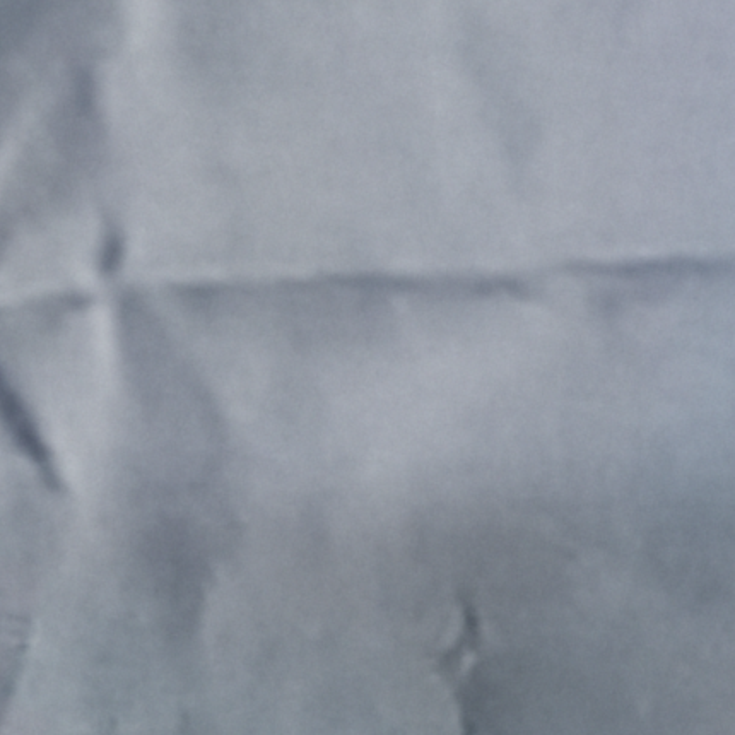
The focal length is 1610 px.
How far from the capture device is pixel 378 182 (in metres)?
0.167

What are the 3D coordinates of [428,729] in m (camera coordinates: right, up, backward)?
(0.007, -0.039, -0.173)

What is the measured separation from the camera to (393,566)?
0.562 ft

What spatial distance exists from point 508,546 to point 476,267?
29 millimetres

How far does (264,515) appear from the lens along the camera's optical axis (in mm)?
170

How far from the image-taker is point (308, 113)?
16.6 centimetres

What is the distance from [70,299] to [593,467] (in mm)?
57

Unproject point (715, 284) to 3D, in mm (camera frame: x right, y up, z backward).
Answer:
(35, 8, -171)

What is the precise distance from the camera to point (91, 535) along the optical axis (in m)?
0.168

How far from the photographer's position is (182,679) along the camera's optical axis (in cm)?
17.0

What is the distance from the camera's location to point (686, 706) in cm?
17.5

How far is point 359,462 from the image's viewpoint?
0.558 ft

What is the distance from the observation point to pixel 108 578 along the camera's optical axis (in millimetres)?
169

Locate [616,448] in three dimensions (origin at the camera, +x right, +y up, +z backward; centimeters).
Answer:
(2.6, -0.9, -17.2)
